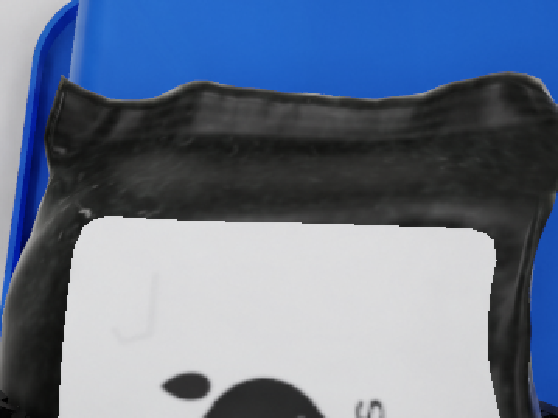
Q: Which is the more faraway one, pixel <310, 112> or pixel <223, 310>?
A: pixel <310, 112>
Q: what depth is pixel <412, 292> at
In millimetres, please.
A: 119
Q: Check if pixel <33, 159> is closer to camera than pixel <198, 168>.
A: nope
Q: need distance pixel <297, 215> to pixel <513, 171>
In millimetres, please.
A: 28
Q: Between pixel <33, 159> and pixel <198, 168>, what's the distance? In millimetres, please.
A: 153
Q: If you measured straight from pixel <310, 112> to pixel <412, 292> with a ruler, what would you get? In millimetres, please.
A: 39
